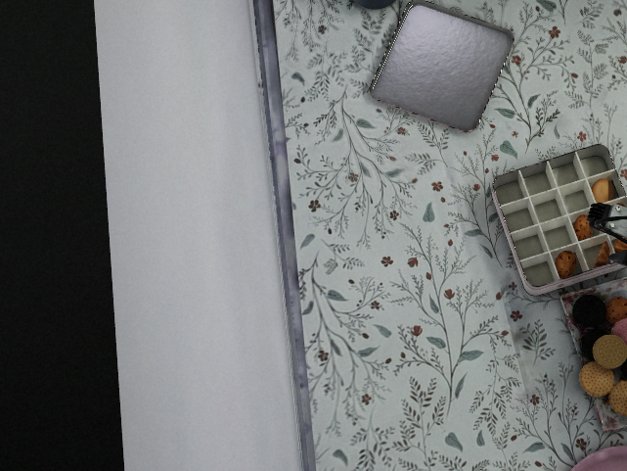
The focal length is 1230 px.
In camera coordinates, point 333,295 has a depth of 1.88 metres.
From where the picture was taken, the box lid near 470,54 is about 1.96 metres away.
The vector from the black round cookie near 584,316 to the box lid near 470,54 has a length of 0.46 metres.
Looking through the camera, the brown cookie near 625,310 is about 1.80 metres away.
